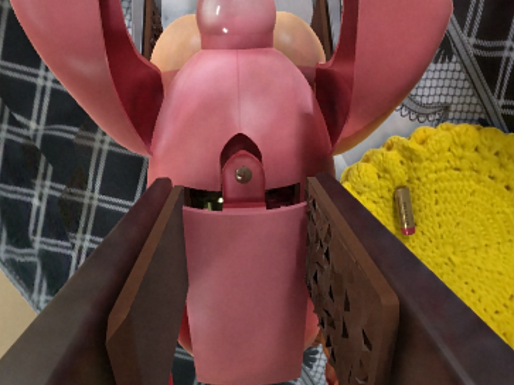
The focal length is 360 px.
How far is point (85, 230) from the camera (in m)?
0.381
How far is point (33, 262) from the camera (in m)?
0.388
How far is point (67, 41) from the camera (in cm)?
6.3
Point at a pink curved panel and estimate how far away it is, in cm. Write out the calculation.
Pixel: (237, 317)
Endpoints: (187, 268), (305, 268)
Apparent size = 305 - 187 = 118 px
True size ~ 2.8 cm
Depth = focal length * true size / apparent size = 360 * 2.8 / 118 = 8.5 cm
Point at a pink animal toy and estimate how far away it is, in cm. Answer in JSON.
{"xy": [184, 123], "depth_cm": 9.1}
